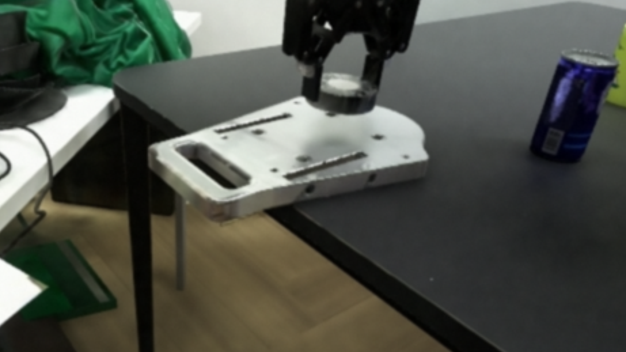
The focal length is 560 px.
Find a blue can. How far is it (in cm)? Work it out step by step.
Pixel: (577, 91)
Opposite edges: (554, 161), (593, 51)
Size in the image = √((593 - 554)² + (161 - 51)²) = 117 px
True size ≈ 11.6 cm
Depth = focal length · true size / size in the image = 560 · 11.6 / 117 = 55.5 cm
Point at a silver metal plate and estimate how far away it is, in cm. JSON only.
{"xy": [261, 155], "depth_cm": 51.9}
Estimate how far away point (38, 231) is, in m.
1.76
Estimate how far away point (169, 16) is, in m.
0.97
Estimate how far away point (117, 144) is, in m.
1.76
